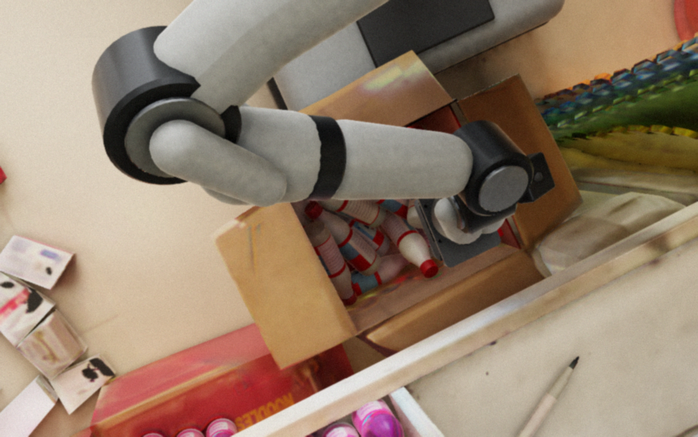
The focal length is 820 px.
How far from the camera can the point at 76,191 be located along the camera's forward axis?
4.367 feet

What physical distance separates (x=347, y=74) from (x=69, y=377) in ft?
2.189

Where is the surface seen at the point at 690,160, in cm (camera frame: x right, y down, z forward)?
(55.3, -9.4, 132.2)

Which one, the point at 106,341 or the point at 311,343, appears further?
the point at 106,341

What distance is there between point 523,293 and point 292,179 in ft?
1.619

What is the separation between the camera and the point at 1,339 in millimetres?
1330

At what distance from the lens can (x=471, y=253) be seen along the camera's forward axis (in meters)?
0.859

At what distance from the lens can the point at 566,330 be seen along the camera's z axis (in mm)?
992

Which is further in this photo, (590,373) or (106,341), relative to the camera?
(106,341)

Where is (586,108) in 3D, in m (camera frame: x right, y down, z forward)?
(0.374, -0.173, 1.286)

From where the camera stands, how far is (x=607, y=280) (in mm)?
966

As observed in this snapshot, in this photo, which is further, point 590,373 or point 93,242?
point 93,242

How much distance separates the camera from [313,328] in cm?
110.9

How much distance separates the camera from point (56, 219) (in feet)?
4.361

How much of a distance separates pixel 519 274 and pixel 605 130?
1.073 feet

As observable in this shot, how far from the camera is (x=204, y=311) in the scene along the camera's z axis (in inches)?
54.71

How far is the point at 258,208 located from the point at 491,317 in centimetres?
33.8
